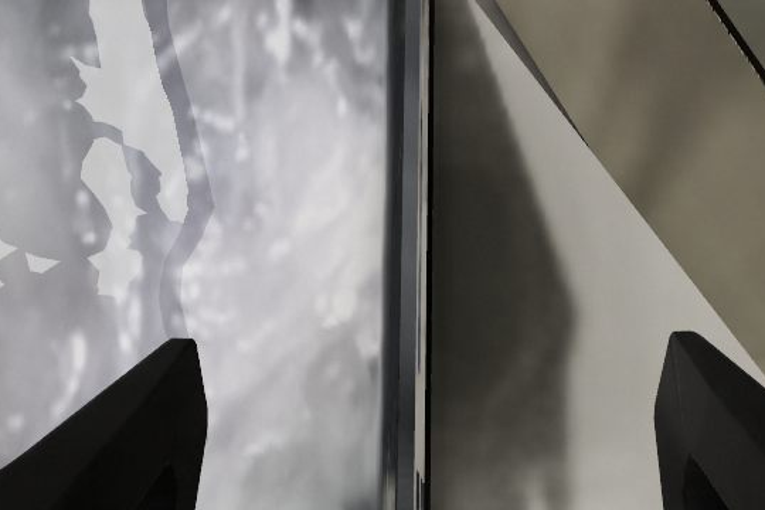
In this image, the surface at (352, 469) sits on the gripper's left.
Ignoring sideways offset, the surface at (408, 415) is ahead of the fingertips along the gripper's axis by 18 mm.
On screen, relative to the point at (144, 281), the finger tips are lower.
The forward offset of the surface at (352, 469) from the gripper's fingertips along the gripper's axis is 62 mm.
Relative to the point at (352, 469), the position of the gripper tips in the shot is higher.
